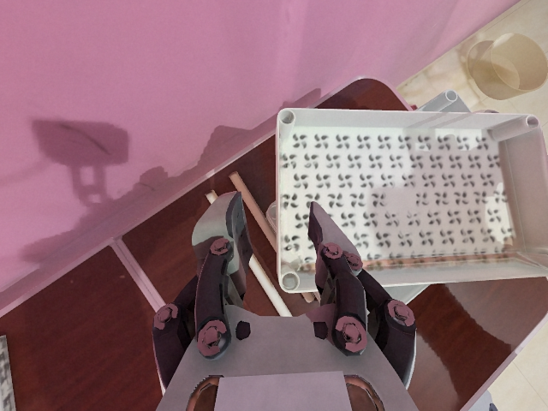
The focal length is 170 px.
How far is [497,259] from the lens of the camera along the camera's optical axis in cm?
20.8

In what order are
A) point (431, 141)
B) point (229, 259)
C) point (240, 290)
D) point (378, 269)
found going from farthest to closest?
point (431, 141) > point (378, 269) > point (240, 290) > point (229, 259)

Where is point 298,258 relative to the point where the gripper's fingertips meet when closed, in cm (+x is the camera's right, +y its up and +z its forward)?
(2.4, -5.8, 6.0)

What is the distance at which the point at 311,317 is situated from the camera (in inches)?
2.36

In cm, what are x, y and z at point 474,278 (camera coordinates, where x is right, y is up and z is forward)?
(20.3, -7.4, 17.4)

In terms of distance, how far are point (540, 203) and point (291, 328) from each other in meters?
0.338

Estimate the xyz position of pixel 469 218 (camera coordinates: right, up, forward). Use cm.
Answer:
(24.0, -1.6, 21.1)

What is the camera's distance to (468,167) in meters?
0.219

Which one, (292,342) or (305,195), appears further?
(305,195)

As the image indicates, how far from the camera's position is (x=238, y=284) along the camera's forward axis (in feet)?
0.306

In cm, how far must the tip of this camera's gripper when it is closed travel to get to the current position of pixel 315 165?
9.9

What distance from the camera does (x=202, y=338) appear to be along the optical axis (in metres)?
0.052

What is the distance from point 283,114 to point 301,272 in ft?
0.563

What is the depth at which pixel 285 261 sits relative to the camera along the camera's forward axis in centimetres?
18.9

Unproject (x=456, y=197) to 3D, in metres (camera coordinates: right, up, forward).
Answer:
(0.226, 0.010, 0.213)

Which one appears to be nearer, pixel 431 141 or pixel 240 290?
pixel 240 290

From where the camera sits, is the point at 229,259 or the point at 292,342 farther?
the point at 229,259

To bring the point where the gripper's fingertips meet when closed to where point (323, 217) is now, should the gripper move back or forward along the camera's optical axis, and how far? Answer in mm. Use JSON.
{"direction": "back", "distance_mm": 25}

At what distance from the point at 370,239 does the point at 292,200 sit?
0.101 m

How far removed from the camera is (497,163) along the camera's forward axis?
0.223 metres

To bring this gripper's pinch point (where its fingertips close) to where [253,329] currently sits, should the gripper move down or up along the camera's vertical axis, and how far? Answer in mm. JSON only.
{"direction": "down", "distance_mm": 42}

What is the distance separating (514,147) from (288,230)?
309 mm

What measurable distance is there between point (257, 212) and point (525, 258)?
1.098ft

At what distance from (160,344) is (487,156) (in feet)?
1.225

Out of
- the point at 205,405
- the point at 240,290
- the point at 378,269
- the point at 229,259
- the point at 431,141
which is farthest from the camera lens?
the point at 431,141

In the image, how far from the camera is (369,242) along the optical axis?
19.8cm

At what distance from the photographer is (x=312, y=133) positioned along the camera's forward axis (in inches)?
8.18
